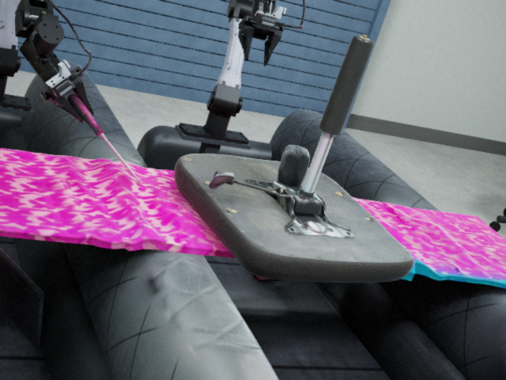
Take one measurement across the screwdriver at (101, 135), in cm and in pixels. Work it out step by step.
True span ≈ 22.7 cm
Endpoints: (70, 94), (133, 176)
Span in pixels = √((133 − 70)² + (176 − 94)²) = 103 px
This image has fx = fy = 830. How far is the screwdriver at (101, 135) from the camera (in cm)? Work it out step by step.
Distance = focal length × true span / span in pixels = 830 × 22.7 / 103 = 182.9 cm
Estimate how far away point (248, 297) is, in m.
2.414
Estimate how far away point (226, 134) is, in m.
2.380
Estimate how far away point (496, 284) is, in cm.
203.1
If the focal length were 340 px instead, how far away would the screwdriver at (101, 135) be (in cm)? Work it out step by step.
Distance = focal length × true span / span in pixels = 340 × 22.7 / 103 = 74.9 cm
